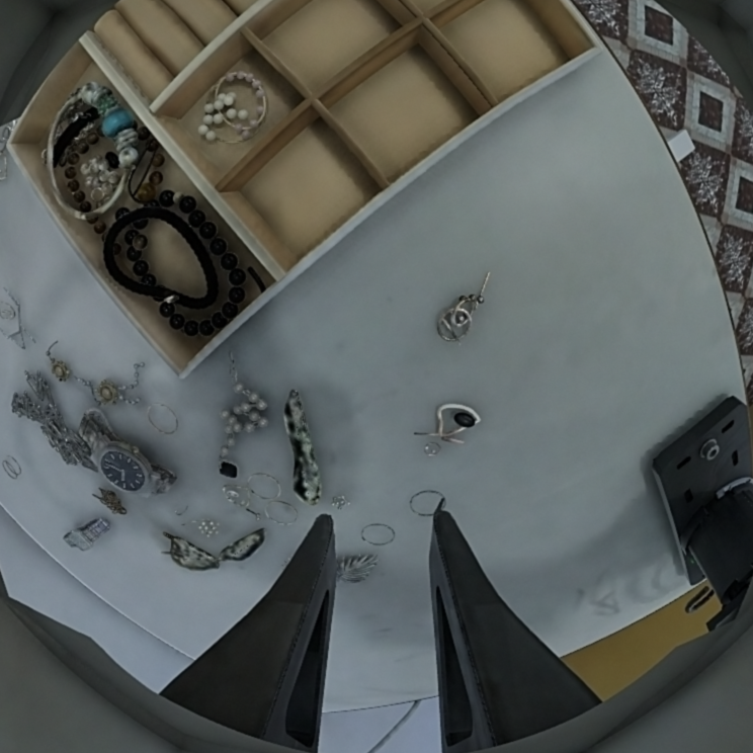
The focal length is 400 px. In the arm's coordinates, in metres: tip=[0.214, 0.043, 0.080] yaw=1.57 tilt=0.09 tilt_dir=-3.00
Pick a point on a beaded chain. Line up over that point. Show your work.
Beaded chain: pixel (224, 467)
Going straight down, the gripper lands at: (390, 381)
Offset right in the image ≈ -0.090 m
Offset up in the image ≈ -0.054 m
Image right, in the arm's axes = (cos(yaw), sin(yaw)) = (cos(1.57), sin(1.57)) = (0.001, 1.000)
Image up, in the arm's axes = (-sin(yaw), cos(yaw)) = (-1.000, 0.001)
Move = offset right * image right + offset up * image up = -0.090 * (0.001, 1.000) + (-0.054) * (-1.000, 0.001) = (0.054, -0.090) m
Target = tip + move = (0.214, 0.043) + (0.054, -0.090) = (0.268, -0.047) m
Distance to move = sqrt(0.054^2 + (-0.090)^2) = 0.105 m
Lined up before moving (within 0.02 m)? 0.105 >= 0.02, so no
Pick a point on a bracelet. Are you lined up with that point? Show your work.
Bracelet: pixel (151, 146)
Going straight down, the gripper lands at: (390, 381)
Offset right in the image ≈ -0.098 m
Offset up in the image ≈ 0.108 m
Image right, in the arm's axes = (cos(yaw), sin(yaw)) = (cos(1.57), sin(1.57)) = (0.001, 1.000)
Image up, in the arm's axes = (-sin(yaw), cos(yaw)) = (-1.000, 0.001)
Move = offset right * image right + offset up * image up = -0.098 * (0.001, 1.000) + 0.108 * (-1.000, 0.001) = (-0.108, -0.098) m
Target = tip + move = (0.214, 0.043) + (-0.108, -0.098) = (0.106, -0.055) m
Distance to move = sqrt((-0.108)^2 + (-0.098)^2) = 0.146 m
Lined up (within 0.02 m)? 0.146 >= 0.02, so no
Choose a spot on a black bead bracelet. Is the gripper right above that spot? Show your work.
Black bead bracelet: pixel (211, 325)
Going straight down, the gripper lands at: (390, 381)
Offset right in the image ≈ -0.077 m
Offset up in the image ≈ 0.030 m
Image right, in the arm's axes = (cos(yaw), sin(yaw)) = (cos(1.57), sin(1.57)) = (0.001, 1.000)
Image up, in the arm's axes = (-sin(yaw), cos(yaw)) = (-1.000, 0.001)
Move = offset right * image right + offset up * image up = -0.077 * (0.001, 1.000) + 0.030 * (-1.000, 0.001) = (-0.030, -0.077) m
Target = tip + move = (0.214, 0.043) + (-0.030, -0.077) = (0.184, -0.034) m
Distance to move = sqrt((-0.030)^2 + (-0.077)^2) = 0.083 m
Lined up (within 0.02 m)? 0.083 >= 0.02, so no
